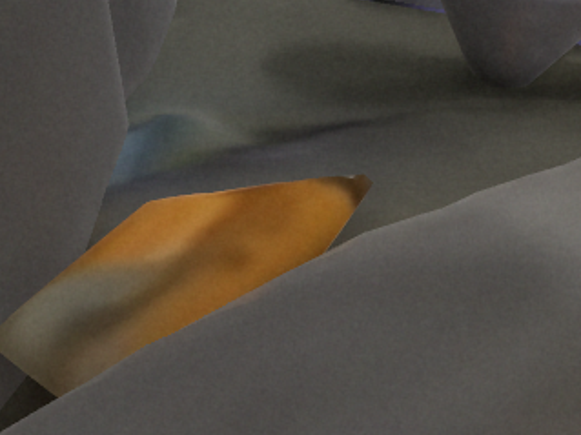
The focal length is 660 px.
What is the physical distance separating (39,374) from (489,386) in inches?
3.91

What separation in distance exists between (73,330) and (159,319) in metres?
0.018

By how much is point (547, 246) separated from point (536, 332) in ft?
0.054

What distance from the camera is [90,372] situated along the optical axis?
0.419 ft

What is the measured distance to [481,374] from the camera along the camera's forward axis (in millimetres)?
69

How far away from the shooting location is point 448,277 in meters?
0.083

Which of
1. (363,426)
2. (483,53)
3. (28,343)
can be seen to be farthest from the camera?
(483,53)

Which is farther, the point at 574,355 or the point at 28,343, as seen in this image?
the point at 28,343

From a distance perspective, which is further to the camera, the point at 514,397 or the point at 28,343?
the point at 28,343

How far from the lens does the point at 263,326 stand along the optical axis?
7.9 centimetres

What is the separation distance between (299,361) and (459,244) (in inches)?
1.16

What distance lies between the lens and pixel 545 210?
9.5cm

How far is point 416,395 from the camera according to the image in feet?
0.220

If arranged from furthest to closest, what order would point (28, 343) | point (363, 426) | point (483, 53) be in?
point (483, 53) > point (28, 343) > point (363, 426)

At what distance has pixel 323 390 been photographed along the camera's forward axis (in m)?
0.068

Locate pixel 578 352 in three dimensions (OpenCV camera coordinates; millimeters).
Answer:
(29, 14, 72)

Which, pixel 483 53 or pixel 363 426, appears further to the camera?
pixel 483 53

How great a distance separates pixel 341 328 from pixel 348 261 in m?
0.016

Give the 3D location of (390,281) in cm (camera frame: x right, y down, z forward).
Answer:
(1.2, 0.8, 8.3)

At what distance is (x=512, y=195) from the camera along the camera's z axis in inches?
4.05

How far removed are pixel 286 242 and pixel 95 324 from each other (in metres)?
0.050

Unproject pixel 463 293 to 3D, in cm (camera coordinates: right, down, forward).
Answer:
(1.9, 0.9, 7.9)

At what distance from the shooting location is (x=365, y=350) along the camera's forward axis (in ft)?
0.238
